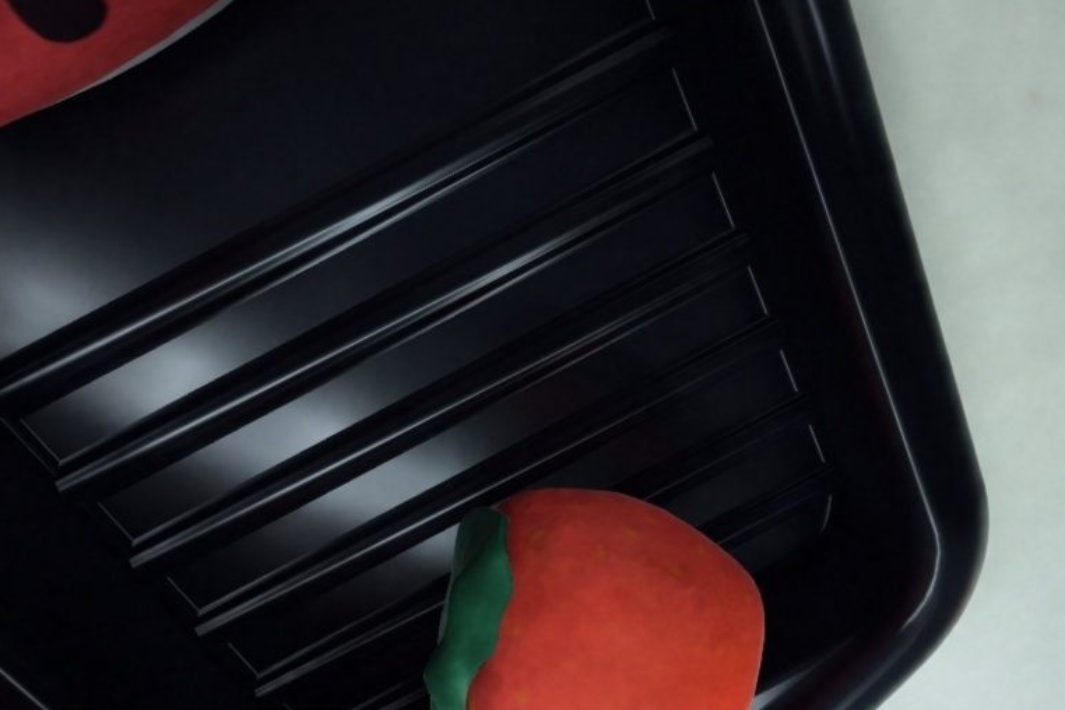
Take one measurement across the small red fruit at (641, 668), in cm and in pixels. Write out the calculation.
Actual span ≈ 4.9 cm
Edges: (440, 621), (754, 695)
Span in pixels = sqrt((754 - 440)^2 + (695 - 621)^2) = 323 px
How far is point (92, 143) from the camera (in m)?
0.102
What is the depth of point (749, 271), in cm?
12.7
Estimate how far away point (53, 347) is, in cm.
10.9
